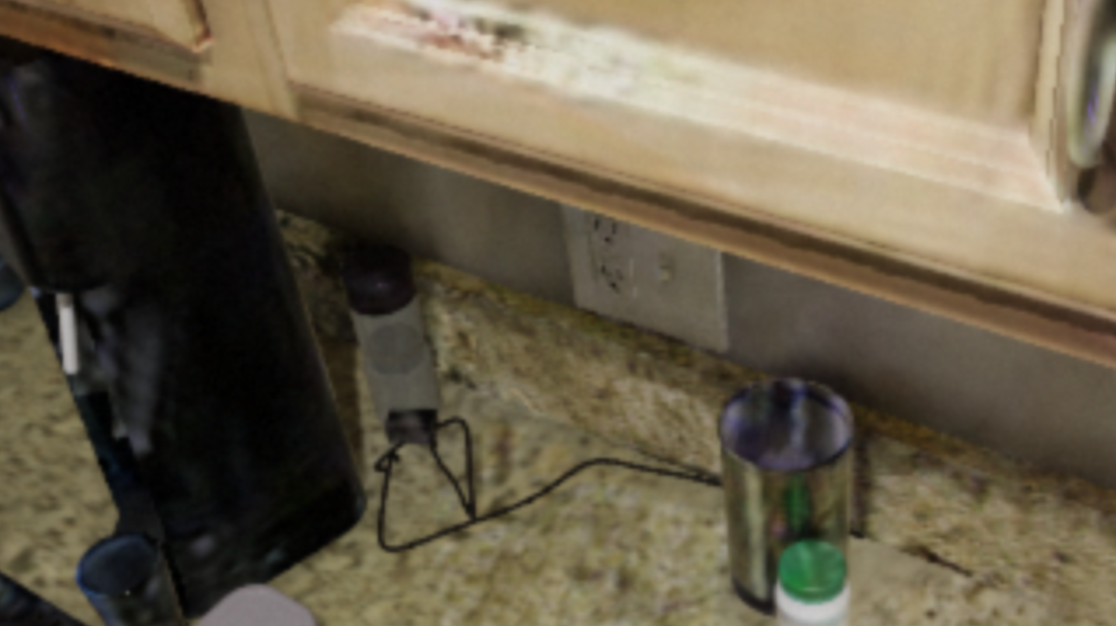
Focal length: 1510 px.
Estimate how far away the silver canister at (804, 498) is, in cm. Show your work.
Real size ~ 7.8 cm
Endpoints: (725, 498), (850, 498)
Size in the image = 850 - 725 = 125 px
Depth = focal length * real size / size in the image = 1510 * 7.8 / 125 = 94.2 cm
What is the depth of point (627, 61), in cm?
48.6
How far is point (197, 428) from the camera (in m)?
0.957
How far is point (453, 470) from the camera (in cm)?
113.1
